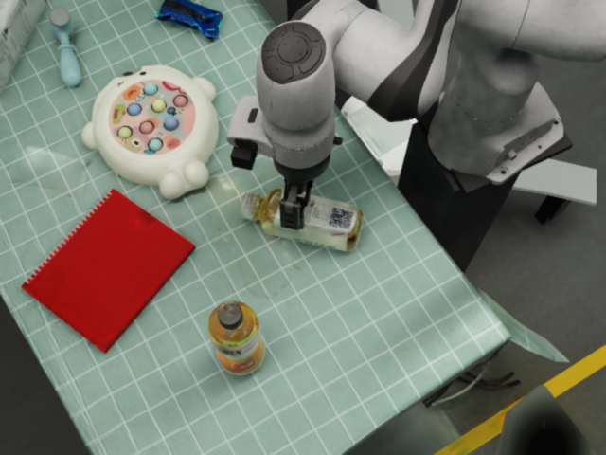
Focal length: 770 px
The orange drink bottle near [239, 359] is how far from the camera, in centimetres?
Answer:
about 103.6 cm
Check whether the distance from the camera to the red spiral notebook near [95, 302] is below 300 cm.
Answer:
yes
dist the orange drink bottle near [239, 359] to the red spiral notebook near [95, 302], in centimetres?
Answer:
about 25.9 cm
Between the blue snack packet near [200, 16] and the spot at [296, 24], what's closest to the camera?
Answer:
the spot at [296, 24]
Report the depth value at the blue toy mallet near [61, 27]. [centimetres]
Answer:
about 129.8 cm
